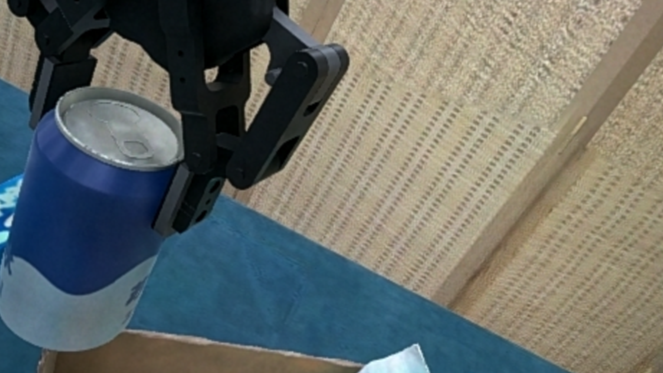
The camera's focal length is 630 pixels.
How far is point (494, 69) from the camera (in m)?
0.993
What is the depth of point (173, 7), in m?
0.210
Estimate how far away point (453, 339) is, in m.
0.731
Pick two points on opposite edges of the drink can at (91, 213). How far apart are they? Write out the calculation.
True span ≈ 12.1 cm
Edges: (57, 351), (123, 90)
Span in the image = sqrt((123 - 57)^2 + (351 - 90)^2) = 269 px
